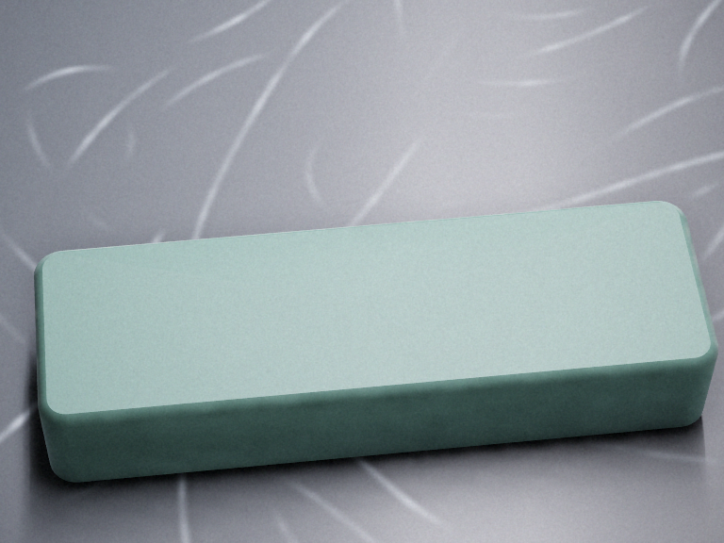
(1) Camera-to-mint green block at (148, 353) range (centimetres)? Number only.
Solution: 43.7
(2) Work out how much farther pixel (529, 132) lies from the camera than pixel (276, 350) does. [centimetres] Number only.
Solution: 6.8
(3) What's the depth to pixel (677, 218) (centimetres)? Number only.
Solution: 45.9
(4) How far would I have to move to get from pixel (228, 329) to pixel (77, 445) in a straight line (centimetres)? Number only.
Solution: 3.9
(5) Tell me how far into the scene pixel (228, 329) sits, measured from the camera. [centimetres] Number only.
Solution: 44.1
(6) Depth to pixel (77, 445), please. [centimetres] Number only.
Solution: 43.5
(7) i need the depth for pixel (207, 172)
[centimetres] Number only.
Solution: 49.8
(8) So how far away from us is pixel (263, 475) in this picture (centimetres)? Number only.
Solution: 45.2
